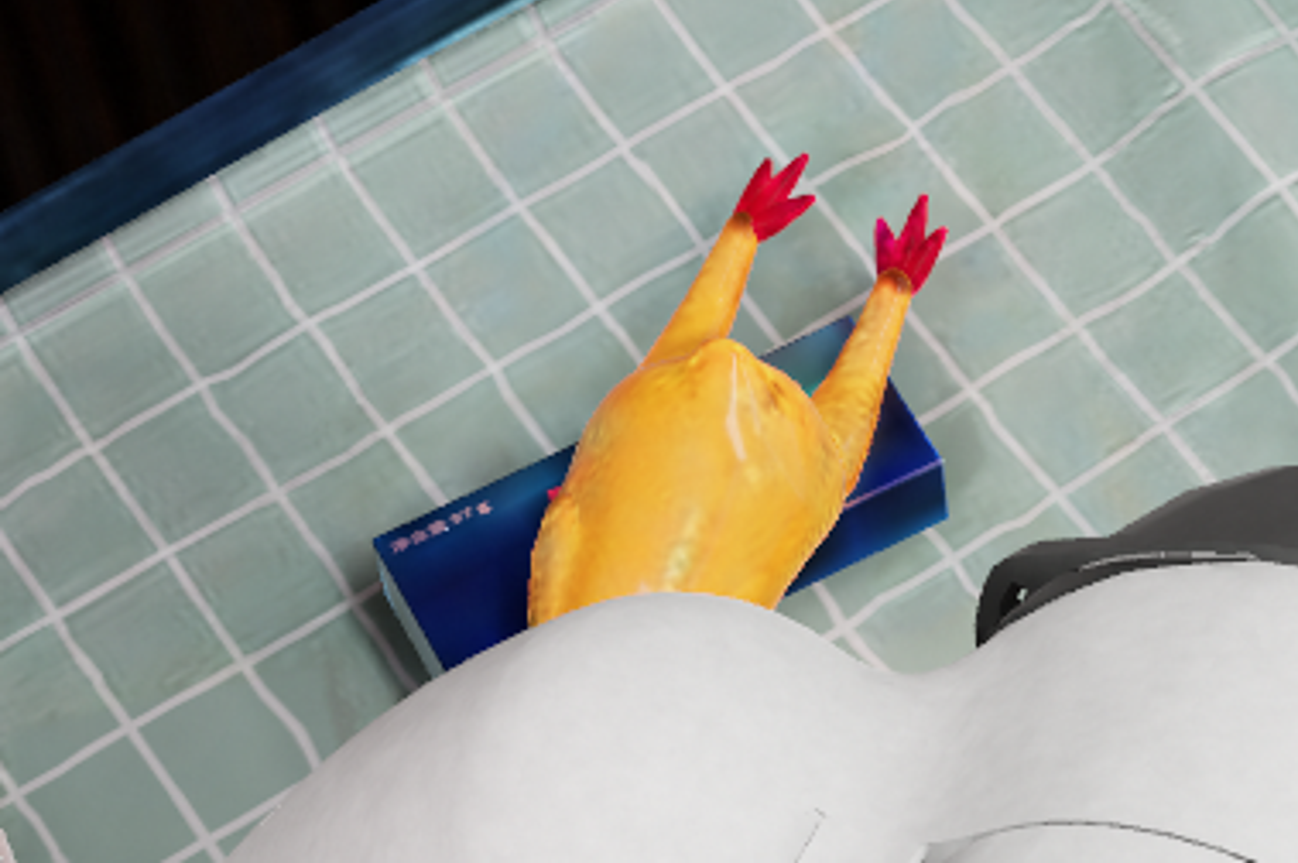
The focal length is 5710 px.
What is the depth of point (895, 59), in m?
1.84
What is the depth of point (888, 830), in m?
0.93
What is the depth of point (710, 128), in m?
1.83
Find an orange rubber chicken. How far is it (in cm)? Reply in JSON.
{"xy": [755, 474], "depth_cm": 164.9}
